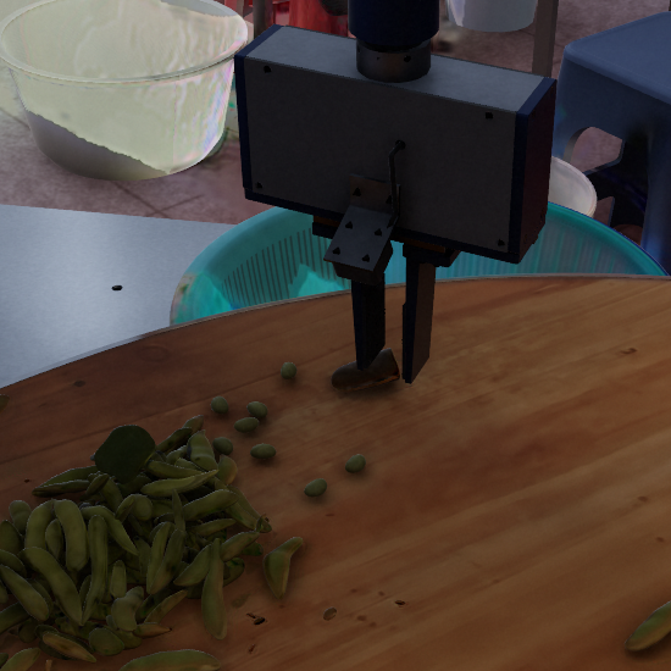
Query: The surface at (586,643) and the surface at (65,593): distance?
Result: 24.1 cm
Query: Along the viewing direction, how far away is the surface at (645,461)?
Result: 73.3 cm
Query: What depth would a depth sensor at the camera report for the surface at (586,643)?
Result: 62.6 cm
